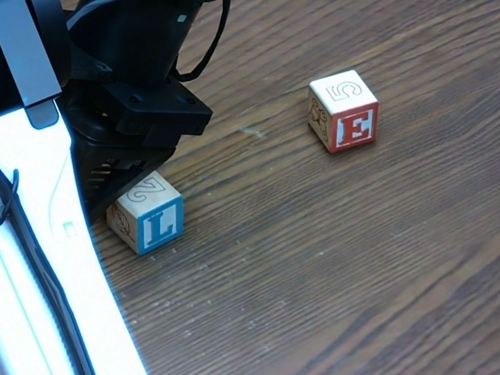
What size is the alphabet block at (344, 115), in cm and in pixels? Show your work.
Real span: about 4.2 cm
Endpoints: (332, 75), (353, 146)
Span in pixels = sqrt((353 - 332)^2 + (146 - 75)^2) = 74 px
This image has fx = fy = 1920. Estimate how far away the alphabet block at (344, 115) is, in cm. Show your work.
Depth = focal length * real span / span in pixels = 1920 * 4.2 / 74 = 109.0 cm
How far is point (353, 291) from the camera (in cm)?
101.8
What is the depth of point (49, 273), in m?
0.646
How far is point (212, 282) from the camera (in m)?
1.023
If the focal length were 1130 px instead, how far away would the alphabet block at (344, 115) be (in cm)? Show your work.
Depth = focal length * real span / span in pixels = 1130 * 4.2 / 74 = 64.1 cm
